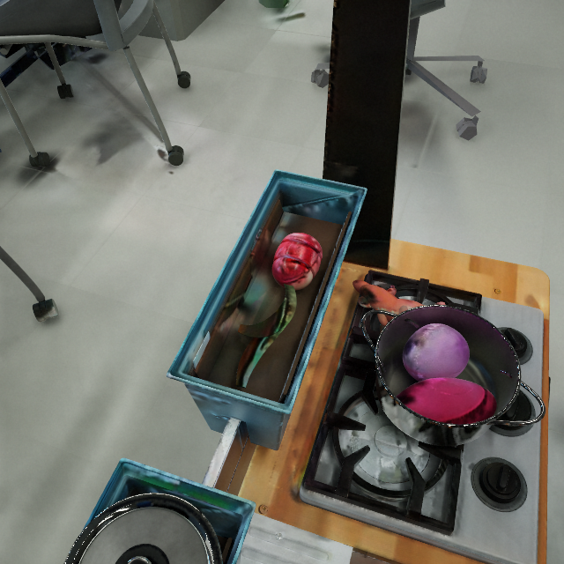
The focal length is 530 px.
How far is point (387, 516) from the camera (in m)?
0.481
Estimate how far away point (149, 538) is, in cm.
33.1
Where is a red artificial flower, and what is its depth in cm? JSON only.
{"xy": [301, 255], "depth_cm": 49.0}
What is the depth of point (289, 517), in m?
0.497
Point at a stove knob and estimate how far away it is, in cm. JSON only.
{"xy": [500, 478], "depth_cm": 47.7}
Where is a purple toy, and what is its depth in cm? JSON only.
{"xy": [442, 341], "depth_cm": 50.8}
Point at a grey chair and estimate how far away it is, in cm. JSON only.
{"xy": [39, 308], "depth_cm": 134.6}
